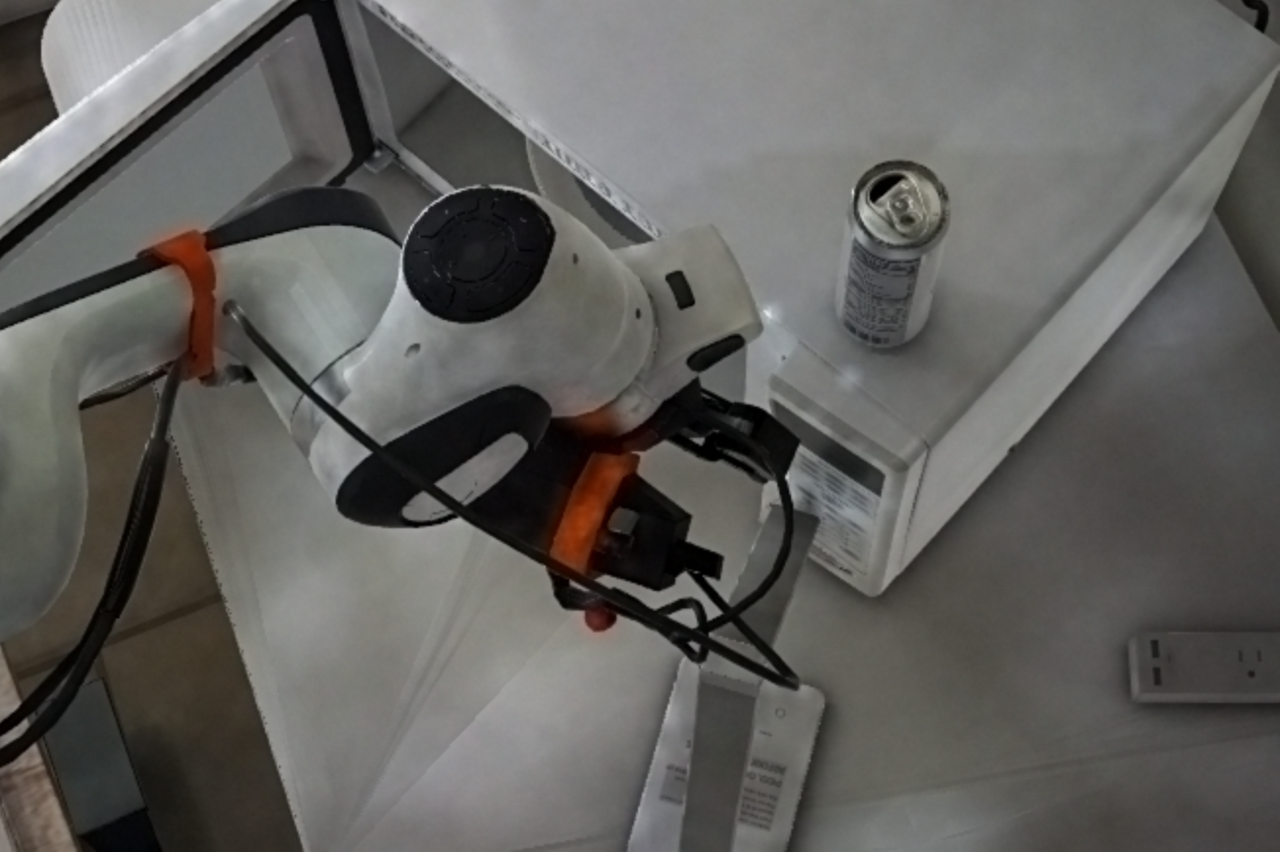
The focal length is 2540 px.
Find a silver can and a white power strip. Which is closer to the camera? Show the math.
Silver can: at (898, 309), depth ≈ 147.8 cm
White power strip: at (1241, 674), depth ≈ 173.4 cm
Comparison: 147.8 < 173.4
Closer to the camera: silver can
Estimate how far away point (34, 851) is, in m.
1.764
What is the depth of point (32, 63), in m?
2.858
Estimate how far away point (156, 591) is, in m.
2.615
